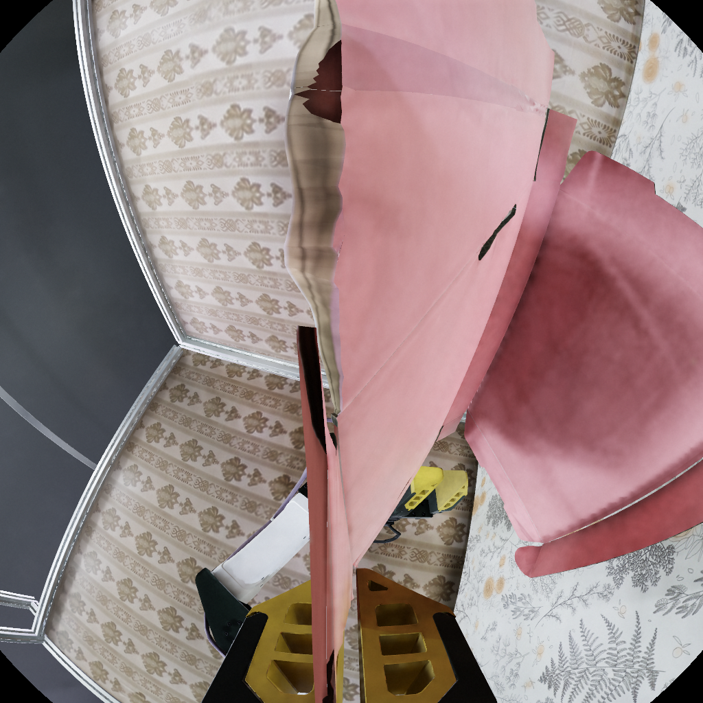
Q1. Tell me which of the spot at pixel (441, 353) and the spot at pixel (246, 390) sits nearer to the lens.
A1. spot at pixel (441, 353)

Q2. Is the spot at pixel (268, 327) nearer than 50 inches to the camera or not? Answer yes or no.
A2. yes

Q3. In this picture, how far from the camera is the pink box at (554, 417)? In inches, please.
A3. 6

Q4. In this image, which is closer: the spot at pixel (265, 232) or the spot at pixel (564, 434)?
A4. spot at pixel (564, 434)

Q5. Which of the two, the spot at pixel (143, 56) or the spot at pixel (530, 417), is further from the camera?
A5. spot at pixel (143, 56)

